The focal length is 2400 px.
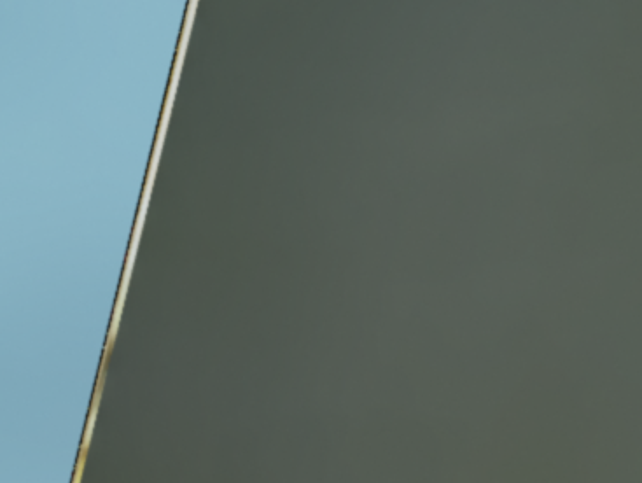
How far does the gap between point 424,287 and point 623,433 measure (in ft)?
0.576

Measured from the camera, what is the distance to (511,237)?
1.543m

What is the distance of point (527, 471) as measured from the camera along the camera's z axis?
1.649m

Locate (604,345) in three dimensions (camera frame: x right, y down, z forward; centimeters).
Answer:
(18.6, 6.8, 158.3)

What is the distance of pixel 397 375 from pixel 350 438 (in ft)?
0.212

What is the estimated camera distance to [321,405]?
163.4 cm

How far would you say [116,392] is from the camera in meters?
1.646

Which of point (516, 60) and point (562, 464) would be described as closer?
point (516, 60)

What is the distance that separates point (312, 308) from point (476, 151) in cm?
16.5

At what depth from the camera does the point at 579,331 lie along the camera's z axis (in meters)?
1.579

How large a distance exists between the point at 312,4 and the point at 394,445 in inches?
13.52

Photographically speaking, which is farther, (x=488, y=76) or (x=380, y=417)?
(x=380, y=417)

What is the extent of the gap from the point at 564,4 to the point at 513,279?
7.99 inches

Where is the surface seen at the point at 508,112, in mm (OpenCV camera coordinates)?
(115, -79, 1491)

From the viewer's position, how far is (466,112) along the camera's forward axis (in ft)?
4.902

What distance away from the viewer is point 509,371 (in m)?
1.603

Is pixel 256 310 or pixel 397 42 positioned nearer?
pixel 397 42

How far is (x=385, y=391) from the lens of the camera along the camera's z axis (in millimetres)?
1622

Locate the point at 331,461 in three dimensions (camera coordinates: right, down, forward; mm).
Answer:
(7, 152, 1661)

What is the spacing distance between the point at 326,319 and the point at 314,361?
0.119 ft

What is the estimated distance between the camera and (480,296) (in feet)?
5.154
